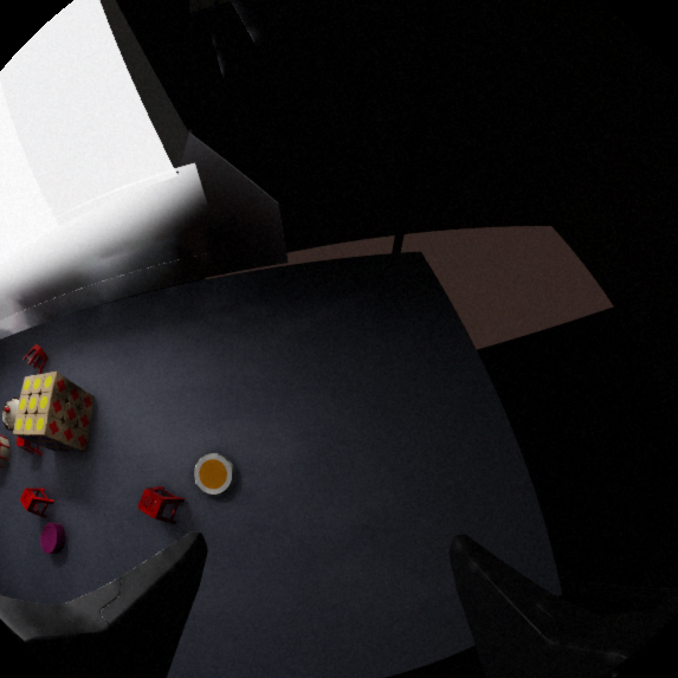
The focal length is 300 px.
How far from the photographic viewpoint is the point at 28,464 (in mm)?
263

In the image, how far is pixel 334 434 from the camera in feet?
1.058

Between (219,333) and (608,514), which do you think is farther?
(608,514)

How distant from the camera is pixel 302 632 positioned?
0.663ft

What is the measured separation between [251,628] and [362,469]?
0.229 m

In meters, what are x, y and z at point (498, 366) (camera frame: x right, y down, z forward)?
(0.712, 0.118, 1.198)

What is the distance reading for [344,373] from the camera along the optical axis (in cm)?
36.2

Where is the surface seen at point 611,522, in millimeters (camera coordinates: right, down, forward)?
(1255, 829, 769)

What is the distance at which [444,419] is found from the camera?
1.085ft

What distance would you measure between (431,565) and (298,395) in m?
0.249

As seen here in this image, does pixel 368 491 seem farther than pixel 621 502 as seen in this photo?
No

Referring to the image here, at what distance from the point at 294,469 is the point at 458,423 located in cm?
19.8

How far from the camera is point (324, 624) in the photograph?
0.209 meters

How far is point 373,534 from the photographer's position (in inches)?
10.41

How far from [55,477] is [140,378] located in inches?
8.79

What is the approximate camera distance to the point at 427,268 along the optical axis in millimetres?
458

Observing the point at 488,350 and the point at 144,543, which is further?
the point at 488,350

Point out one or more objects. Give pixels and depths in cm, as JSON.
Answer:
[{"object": "puzzle cube", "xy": [62, 415], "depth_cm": 25.6}, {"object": "purple cylinder", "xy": [56, 533], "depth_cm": 20.7}, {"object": "red toy stool", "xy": [150, 492], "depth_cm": 24.1}]
